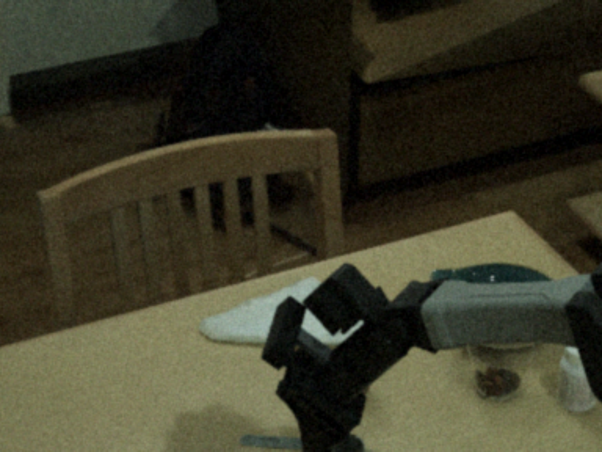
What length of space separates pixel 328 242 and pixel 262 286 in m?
0.257

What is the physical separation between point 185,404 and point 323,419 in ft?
1.100

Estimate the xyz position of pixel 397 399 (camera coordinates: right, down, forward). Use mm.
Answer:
(125, 225, 2243)

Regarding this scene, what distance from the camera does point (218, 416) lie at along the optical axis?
7.263ft

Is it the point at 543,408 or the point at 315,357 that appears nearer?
the point at 315,357

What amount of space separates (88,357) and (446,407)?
0.486 meters

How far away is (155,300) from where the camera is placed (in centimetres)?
264.7

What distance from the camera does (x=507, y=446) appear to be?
2.165 meters

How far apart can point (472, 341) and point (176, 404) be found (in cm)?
56.4

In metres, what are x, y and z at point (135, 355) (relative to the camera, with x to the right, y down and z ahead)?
(-0.223, 0.175, 2.322)

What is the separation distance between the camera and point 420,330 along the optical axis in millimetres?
1821

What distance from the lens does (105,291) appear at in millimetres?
3765

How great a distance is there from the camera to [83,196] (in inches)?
98.99

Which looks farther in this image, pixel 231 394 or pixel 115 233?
pixel 115 233

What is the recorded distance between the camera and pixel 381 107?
3936 millimetres

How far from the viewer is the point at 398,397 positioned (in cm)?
224.6

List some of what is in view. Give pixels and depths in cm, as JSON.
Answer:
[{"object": "utensil", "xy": [284, 443], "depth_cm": 202.8}]

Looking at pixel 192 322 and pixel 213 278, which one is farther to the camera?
pixel 213 278
